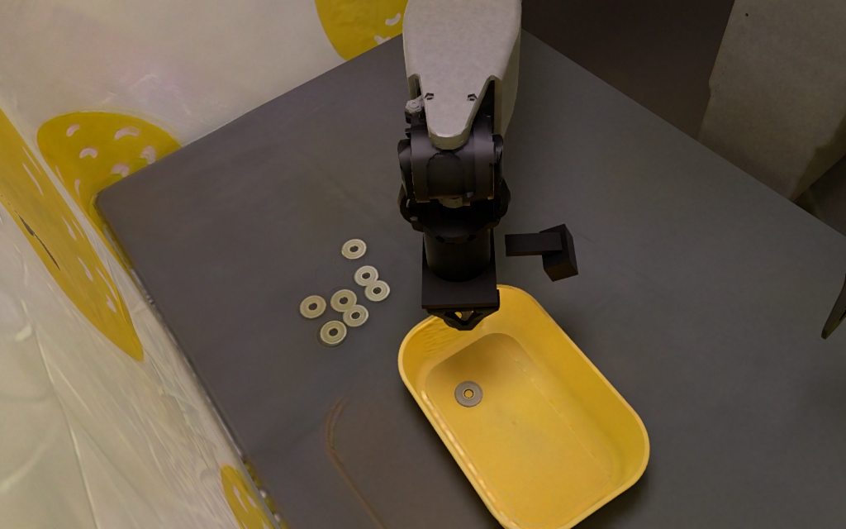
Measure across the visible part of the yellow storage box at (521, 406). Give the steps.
True size ~ 16.9 cm
Edge pixels: (451, 454), (590, 361)
Size in pixels = sqrt((590 - 451)**2 + (454 - 361)**2) = 167 px
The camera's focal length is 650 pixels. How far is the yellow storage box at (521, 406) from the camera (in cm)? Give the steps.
Depth = focal length * true size / size in pixels = 650 * 16.9 / 167 = 65.8 cm
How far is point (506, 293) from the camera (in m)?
0.711
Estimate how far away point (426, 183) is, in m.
0.470
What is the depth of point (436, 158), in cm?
46.4
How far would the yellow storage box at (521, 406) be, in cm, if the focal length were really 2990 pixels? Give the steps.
Depth = focal length * true size / size in pixels = 2990 * 16.9 / 167 = 302.6 cm
